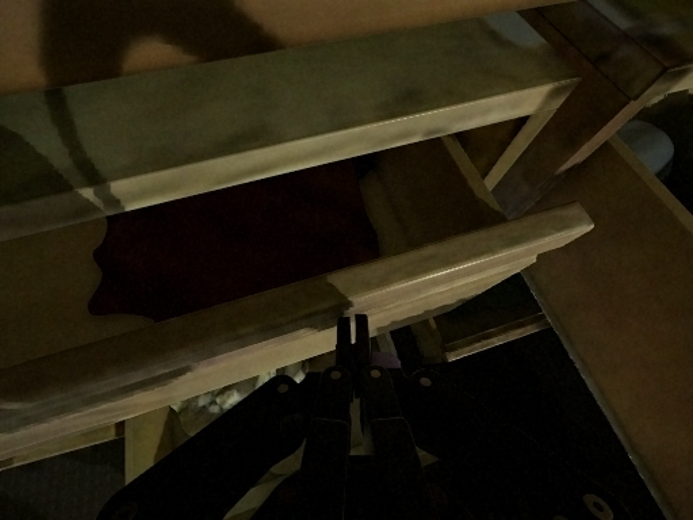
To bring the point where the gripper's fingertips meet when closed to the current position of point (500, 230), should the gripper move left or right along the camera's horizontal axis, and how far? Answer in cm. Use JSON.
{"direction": "right", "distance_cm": 7.3}

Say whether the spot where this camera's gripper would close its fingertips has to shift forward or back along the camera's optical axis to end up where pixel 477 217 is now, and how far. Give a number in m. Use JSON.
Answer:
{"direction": "forward", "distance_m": 0.045}

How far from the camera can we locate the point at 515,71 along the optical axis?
0.144m

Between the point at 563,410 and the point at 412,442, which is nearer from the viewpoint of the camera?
the point at 412,442

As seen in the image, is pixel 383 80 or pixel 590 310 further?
pixel 590 310

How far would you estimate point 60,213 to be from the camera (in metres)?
0.115

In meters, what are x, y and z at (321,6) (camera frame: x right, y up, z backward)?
(-0.002, 0.024, -0.025)

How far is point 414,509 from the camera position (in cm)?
6.0

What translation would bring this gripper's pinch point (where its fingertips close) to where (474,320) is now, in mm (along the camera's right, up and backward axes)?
(373, -139, -637)

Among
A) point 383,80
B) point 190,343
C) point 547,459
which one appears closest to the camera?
point 547,459

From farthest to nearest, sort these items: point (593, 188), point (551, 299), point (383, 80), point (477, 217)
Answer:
1. point (551, 299)
2. point (593, 188)
3. point (477, 217)
4. point (383, 80)

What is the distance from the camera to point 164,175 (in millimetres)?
115

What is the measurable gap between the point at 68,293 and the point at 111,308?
0.061 m

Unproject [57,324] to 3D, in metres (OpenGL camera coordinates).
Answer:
(-0.304, -0.068, -0.280)

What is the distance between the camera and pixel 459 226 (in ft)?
0.710

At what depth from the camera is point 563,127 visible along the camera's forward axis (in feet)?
0.654

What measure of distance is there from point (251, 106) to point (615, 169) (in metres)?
0.260

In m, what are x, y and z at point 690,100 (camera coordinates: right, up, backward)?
(0.459, 0.212, -0.355)

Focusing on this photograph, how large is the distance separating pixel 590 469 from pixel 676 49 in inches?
38.51

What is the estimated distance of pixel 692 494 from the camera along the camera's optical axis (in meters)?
0.210

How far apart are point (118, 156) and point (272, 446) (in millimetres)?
136

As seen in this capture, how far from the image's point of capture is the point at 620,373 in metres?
0.239

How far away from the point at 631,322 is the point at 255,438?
11.58 inches

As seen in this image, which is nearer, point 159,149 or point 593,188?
point 159,149

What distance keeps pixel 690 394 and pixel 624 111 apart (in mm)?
207

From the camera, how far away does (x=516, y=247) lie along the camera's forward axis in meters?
0.130

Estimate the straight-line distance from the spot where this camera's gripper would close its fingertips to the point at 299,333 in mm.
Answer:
32
